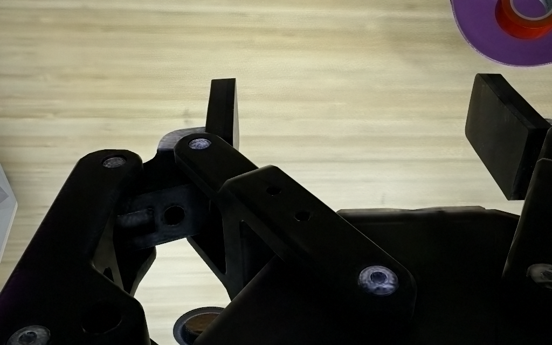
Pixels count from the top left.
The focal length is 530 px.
<question>Is the point at (79, 25) less than 20 centimetres from the gripper's fingertips? (Y/N)</question>
<answer>N</answer>
<question>Looking at the gripper, is the point at (377, 205) off to its left or its right? Reply in plain English.</question>
<answer>The point at (377, 205)? right.</answer>
<question>how much left or right till im lined up with the point at (14, 14)
Reply in plain English.</question>
<answer>22.4 centimetres to the left, more or less.</answer>
<question>In the approach direction, what's the distance between the fingertips and the point at (14, 14)? Reply in plain English.</question>
<answer>Approx. 28.2 centimetres.</answer>
<question>The point at (377, 205): how far in front of the fingers, along the direction the hand points? Reply in plain English.</question>
<answer>That'd be 31.5 centimetres.</answer>
